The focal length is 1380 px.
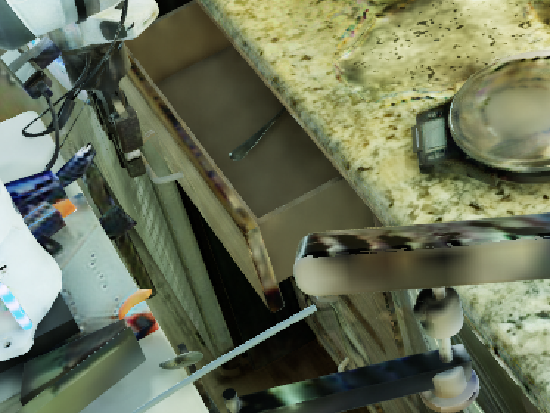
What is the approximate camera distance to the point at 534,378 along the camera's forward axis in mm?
1193

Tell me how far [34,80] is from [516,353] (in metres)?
0.629

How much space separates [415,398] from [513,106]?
53.6 centimetres

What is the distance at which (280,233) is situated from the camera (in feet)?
5.050

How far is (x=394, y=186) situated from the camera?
4.557ft

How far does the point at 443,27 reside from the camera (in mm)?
1545

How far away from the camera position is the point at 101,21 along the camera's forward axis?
60.55 inches

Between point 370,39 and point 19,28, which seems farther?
point 370,39

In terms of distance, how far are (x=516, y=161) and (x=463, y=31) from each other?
0.829 ft

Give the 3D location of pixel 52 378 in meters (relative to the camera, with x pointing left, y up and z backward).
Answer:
(0.220, -0.170, -1.349)

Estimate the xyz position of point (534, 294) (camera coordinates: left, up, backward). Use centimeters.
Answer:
(-23.4, -7.9, -125.4)

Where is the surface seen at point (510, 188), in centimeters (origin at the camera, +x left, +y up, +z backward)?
(-22.9, 1.8, -135.2)

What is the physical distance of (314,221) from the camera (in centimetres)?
155.3

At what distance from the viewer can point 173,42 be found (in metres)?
1.850

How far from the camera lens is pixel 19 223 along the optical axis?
1354mm

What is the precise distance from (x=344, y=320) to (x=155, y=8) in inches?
24.93

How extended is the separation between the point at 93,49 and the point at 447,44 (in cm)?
39.8

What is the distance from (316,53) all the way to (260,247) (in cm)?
23.4

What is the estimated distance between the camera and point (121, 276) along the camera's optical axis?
1.441 meters

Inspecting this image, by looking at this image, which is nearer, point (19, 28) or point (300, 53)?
point (19, 28)
